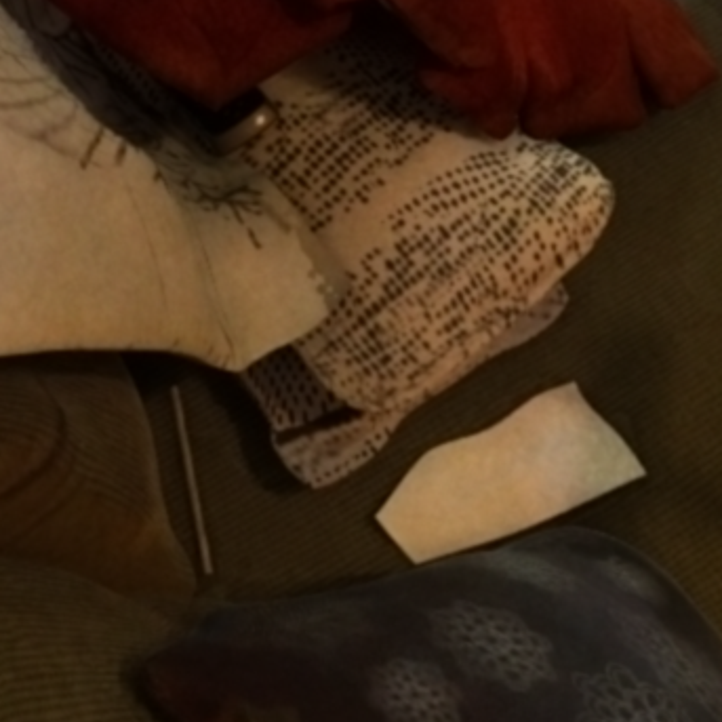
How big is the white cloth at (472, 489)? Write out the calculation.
Physical size ≈ 18.4 cm
Opposite edges: (385, 530), (610, 426)
Apparent size = √((610 − 385)² + (530 − 426)²) = 248 px
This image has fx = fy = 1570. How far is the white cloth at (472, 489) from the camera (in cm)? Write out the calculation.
Depth = focal length × physical size ÷ apparent size = 1570 × 18.4 ÷ 248 = 116.5 cm
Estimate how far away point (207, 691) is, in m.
0.789
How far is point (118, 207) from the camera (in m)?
0.883
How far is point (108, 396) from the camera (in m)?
0.969
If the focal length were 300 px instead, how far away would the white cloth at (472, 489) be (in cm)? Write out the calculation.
Depth = focal length × physical size ÷ apparent size = 300 × 18.4 ÷ 248 = 22.3 cm
